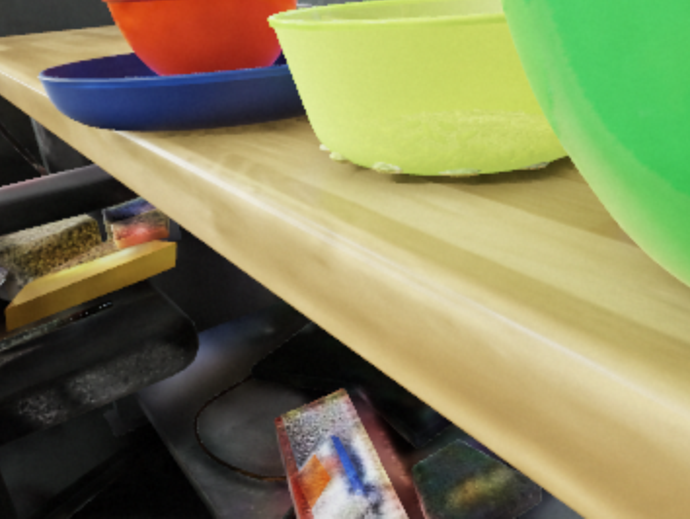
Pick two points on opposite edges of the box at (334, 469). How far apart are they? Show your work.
Real span ≈ 12.4 cm
Edge pixels: (290, 489), (375, 452)
Span in the image = √((375 - 290)² + (489 - 452)²) = 93 px
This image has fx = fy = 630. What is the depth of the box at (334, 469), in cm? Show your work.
Distance = focal length × real span / span in the image = 630 × 12.4 / 93 = 84.0 cm
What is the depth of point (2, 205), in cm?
51.2
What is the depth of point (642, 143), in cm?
7.9
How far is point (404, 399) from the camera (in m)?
1.019
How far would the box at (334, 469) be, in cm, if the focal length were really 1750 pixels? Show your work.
Distance = focal length × real span / span in the image = 1750 × 12.4 / 93 = 233.3 cm
